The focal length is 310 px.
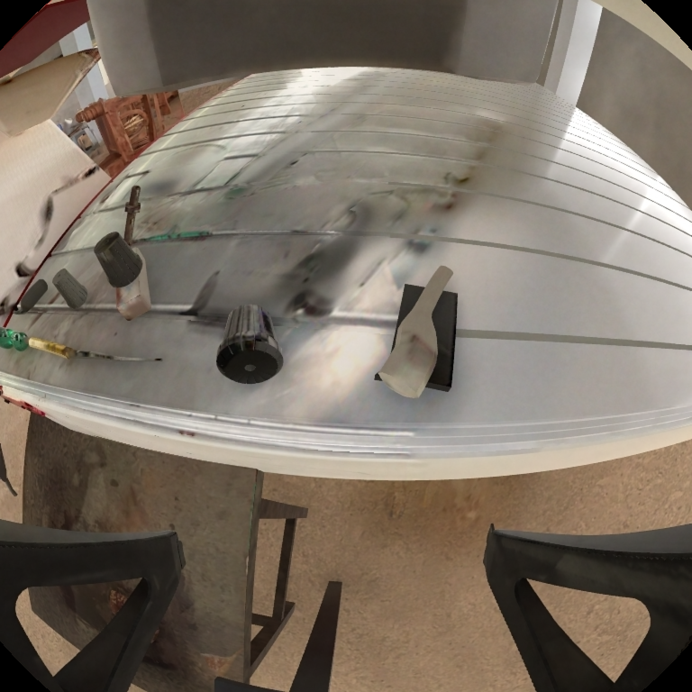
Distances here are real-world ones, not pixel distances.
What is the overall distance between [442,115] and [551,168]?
0.984 feet

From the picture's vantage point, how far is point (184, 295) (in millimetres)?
300

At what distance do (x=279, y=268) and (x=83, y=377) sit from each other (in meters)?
0.247

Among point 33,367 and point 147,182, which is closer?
point 33,367

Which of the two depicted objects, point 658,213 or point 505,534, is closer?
point 505,534

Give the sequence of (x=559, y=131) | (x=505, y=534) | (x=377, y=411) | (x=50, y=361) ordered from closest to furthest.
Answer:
(x=505, y=534), (x=377, y=411), (x=50, y=361), (x=559, y=131)

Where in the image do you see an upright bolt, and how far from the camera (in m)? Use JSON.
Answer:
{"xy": [131, 212], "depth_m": 0.317}

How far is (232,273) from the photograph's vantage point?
31.4 cm

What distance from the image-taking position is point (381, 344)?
266 millimetres

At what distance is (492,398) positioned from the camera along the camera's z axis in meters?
0.238

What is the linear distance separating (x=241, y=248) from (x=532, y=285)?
0.333m

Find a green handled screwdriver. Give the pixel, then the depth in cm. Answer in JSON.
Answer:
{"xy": [19, 343], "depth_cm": 24.6}

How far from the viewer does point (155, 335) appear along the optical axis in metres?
0.274

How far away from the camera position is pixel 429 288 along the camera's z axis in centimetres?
27.0

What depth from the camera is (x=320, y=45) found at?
1.1cm

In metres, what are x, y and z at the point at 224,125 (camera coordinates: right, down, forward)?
(-0.293, -0.533, 0.588)

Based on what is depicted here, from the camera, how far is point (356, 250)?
1.073 ft

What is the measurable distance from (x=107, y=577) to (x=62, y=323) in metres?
0.410

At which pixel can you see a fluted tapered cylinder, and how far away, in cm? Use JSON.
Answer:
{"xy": [241, 349], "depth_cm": 20.7}

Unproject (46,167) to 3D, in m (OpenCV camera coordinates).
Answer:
(-0.616, -0.367, 0.353)

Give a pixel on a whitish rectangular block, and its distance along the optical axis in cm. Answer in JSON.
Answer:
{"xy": [127, 304], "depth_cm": 26.5}
